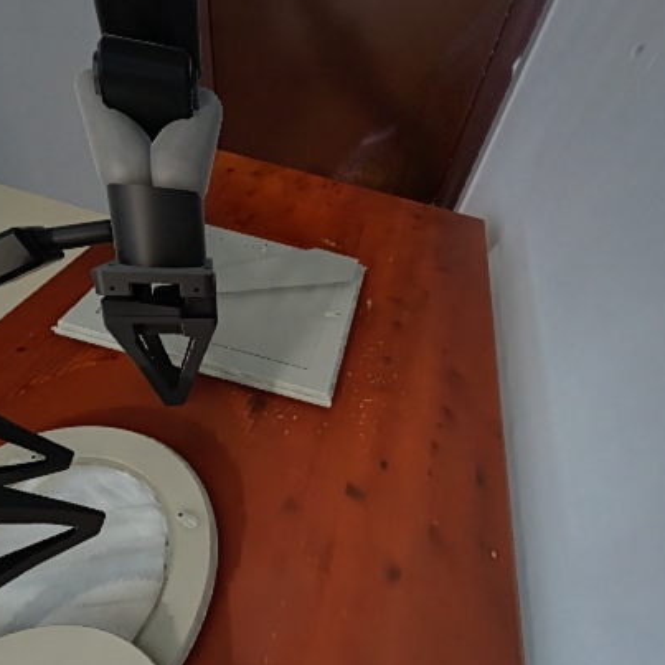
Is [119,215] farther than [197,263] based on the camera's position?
No

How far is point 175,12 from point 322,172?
1274 millimetres

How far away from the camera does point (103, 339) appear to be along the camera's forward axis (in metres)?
0.39

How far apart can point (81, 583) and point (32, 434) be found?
0.11 meters

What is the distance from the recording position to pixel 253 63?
130.8 cm

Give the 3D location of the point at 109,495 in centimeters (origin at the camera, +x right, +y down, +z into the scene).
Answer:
(-18.8, 14.2, 27.3)

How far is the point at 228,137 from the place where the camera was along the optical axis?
1472 mm

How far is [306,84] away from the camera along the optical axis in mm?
1311

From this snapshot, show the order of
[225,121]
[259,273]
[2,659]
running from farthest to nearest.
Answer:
[225,121], [259,273], [2,659]

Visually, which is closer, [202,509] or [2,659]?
[2,659]

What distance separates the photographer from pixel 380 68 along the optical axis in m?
1.24

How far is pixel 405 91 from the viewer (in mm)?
1258

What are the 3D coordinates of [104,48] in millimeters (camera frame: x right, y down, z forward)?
(-130, -153, 224)

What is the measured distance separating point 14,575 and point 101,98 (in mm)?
267

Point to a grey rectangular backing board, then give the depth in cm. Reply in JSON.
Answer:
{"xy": [278, 296], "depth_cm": 48.1}

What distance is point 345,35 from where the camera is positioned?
121.2cm

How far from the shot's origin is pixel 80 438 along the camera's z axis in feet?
0.96

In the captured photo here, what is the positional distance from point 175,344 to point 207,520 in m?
0.20
